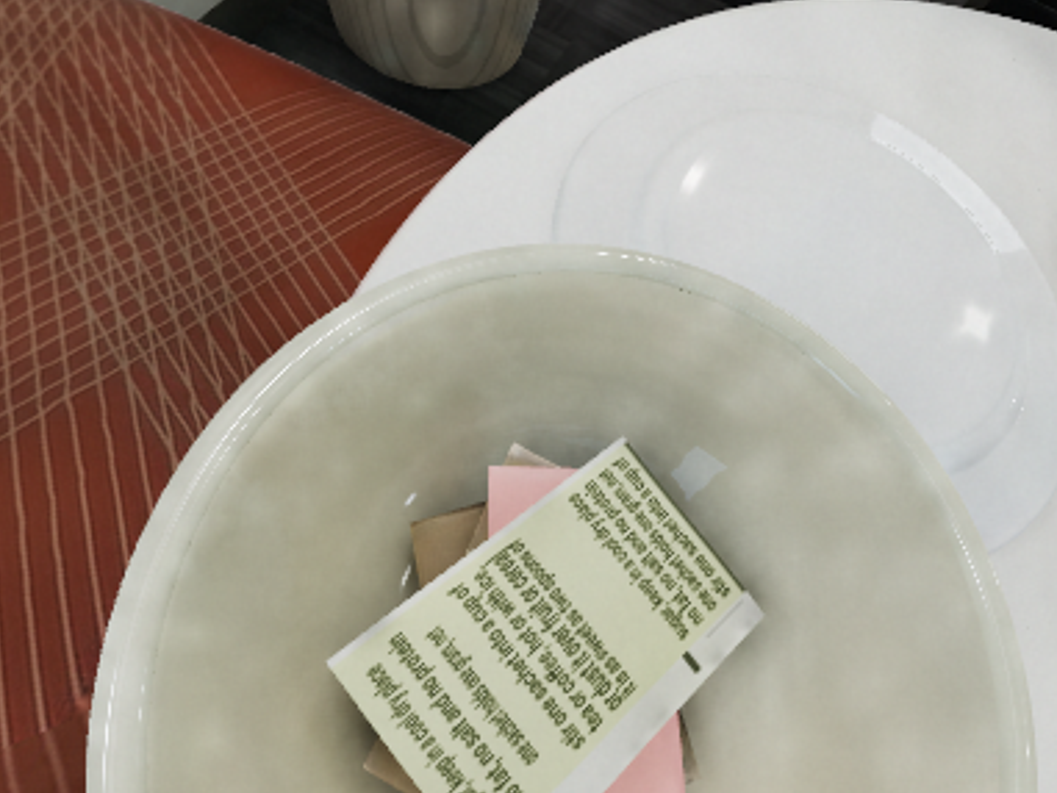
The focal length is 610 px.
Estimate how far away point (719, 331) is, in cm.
11.8
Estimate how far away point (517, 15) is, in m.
1.10
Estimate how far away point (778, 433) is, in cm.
12.8
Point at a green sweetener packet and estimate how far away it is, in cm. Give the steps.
Position in the image: (559, 591)
Endpoints: (413, 779), (712, 549)
Span in the image = sqrt((712 - 413)**2 + (779 - 549)**2) = 377 px
True span ~ 6.7 cm
Depth = focal length * true span / span in the image = 610 * 6.7 / 377 = 10.8 cm
